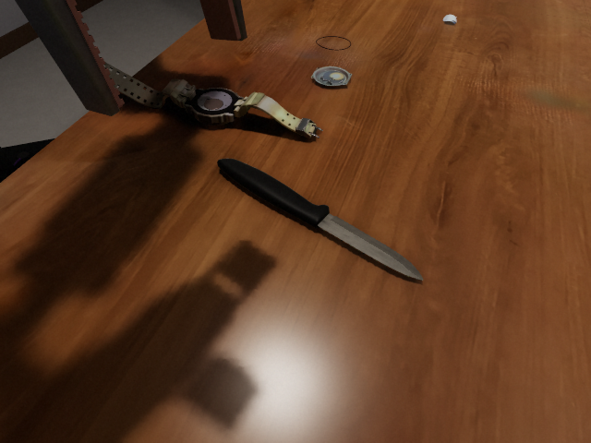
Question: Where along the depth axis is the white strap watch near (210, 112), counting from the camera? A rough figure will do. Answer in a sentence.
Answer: From where the picture was taken, the white strap watch near (210, 112) is about 40 cm away.

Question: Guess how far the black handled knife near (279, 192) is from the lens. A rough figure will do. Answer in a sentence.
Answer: The camera sees the black handled knife near (279, 192) at a depth of 33 cm.

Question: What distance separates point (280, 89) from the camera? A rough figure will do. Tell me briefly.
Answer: Point (280, 89) appears at a camera distance of 45 cm.

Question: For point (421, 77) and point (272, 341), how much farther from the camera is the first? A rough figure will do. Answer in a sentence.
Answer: Relative to the camera, point (421, 77) is deeper than point (272, 341) by 22 cm.

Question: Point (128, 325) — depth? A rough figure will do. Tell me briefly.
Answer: Looking through the camera, point (128, 325) is about 26 cm away.

